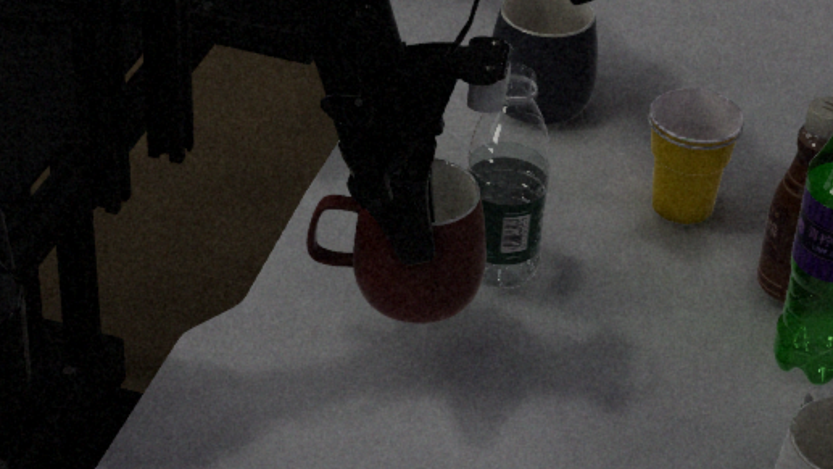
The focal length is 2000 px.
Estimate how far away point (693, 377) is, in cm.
142.7
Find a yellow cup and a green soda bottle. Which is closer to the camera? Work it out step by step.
Yellow cup: at (685, 186), depth ~ 154.3 cm
Green soda bottle: at (830, 223), depth ~ 133.4 cm
Compare the depths: 133.4 < 154.3
Closer to the camera: green soda bottle
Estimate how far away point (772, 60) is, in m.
1.767
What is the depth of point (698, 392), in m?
1.415
